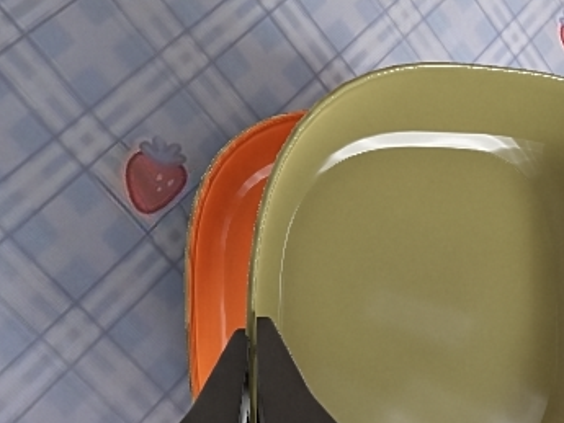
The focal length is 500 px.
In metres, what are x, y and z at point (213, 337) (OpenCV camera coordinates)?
(-0.026, 0.047, 0.194)

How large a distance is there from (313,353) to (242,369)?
5.6cm

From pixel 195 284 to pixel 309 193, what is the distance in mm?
56

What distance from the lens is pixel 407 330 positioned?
158 mm

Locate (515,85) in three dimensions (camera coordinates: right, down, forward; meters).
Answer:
(0.066, -0.036, 0.144)

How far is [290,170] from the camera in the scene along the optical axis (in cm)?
13.0

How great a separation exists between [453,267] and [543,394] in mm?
58

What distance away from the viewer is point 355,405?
0.15 metres

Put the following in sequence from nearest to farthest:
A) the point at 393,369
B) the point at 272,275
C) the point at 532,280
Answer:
the point at 272,275 < the point at 393,369 < the point at 532,280

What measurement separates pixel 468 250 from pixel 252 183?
8.3 cm

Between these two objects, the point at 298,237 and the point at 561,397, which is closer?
the point at 298,237

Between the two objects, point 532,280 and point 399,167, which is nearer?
point 399,167

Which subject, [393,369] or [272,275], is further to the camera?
[393,369]

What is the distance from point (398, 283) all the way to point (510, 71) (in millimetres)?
68

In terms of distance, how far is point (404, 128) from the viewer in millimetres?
151

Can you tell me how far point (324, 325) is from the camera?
0.14 metres

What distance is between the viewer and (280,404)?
0.07 meters

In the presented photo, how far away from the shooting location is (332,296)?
146mm

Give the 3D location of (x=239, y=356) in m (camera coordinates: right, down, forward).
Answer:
(-0.008, 0.027, 0.096)

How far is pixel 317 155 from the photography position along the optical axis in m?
0.14

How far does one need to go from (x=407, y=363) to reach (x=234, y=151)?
0.09m

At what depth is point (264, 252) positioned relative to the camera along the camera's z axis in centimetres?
12.9

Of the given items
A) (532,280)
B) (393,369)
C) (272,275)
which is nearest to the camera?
(272,275)
